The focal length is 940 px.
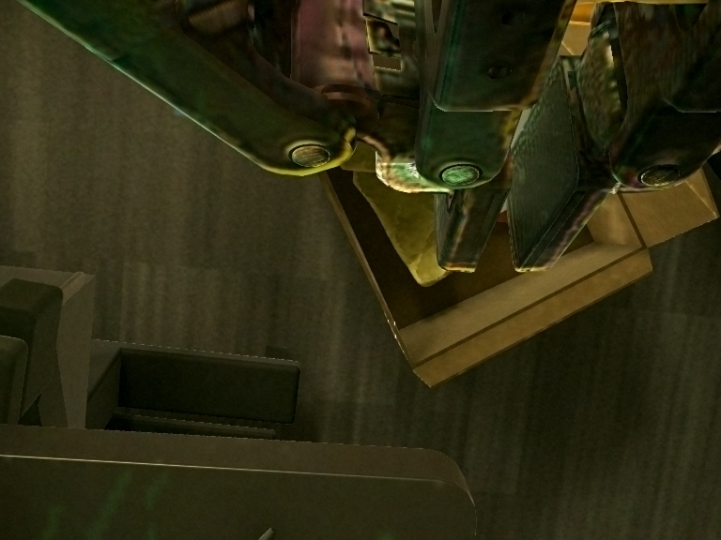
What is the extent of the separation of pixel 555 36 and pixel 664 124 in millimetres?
29

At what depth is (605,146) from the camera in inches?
5.07

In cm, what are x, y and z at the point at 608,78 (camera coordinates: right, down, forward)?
(3.4, -2.6, 12.8)

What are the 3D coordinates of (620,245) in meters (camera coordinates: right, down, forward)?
(0.281, -0.027, 1.029)

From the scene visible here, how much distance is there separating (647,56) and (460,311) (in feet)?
3.165

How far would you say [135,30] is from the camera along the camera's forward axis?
9.5cm

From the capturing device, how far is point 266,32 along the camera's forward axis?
0.426 feet

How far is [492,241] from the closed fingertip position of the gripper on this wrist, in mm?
945

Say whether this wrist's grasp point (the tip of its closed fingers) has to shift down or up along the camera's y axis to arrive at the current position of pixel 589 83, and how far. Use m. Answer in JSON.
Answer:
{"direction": "up", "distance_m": 0.018}

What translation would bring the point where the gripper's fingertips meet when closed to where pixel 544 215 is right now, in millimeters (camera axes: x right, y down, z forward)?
(5, -1, -21)

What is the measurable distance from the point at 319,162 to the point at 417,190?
0.025 meters

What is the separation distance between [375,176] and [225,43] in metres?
0.919

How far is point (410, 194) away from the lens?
40.64 inches

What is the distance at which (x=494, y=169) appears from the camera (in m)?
0.125

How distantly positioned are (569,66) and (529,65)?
4.8 centimetres

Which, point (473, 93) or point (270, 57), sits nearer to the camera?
point (473, 93)

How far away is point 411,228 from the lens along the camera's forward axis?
1046mm

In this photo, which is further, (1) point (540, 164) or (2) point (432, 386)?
(2) point (432, 386)

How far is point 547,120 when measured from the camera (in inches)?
5.83

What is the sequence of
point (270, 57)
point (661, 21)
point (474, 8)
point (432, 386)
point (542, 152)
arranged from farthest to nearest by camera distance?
1. point (432, 386)
2. point (542, 152)
3. point (270, 57)
4. point (661, 21)
5. point (474, 8)

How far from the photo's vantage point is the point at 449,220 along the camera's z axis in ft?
0.495

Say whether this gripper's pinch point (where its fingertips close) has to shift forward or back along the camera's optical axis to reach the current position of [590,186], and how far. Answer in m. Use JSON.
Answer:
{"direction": "back", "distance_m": 0.037}

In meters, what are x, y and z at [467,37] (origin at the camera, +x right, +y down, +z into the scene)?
(0.010, -0.022, 0.091)

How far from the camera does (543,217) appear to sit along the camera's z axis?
15.1 cm

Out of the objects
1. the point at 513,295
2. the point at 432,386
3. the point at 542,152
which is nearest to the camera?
the point at 542,152

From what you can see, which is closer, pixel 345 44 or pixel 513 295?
pixel 345 44
